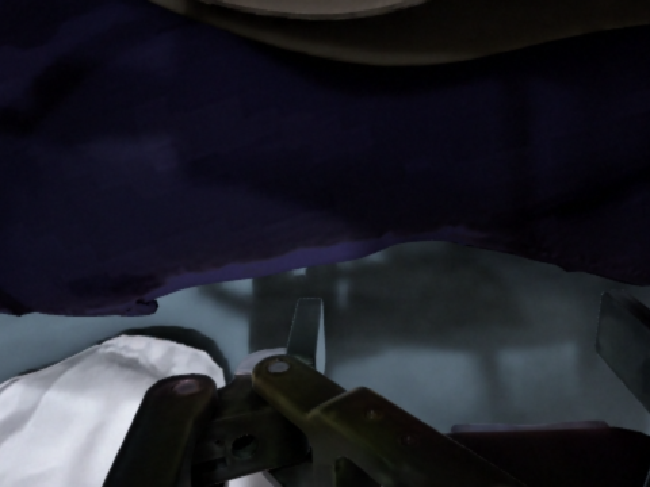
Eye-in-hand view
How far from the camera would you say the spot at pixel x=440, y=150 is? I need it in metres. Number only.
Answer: 0.120
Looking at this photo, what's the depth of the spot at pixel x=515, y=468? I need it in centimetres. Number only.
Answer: 8.2
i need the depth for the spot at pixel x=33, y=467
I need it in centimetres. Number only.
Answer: 17.9
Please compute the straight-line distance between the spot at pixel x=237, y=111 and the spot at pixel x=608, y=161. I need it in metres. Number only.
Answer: 0.097
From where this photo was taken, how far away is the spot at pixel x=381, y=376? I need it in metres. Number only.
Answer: 0.182
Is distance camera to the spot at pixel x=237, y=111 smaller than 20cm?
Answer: yes
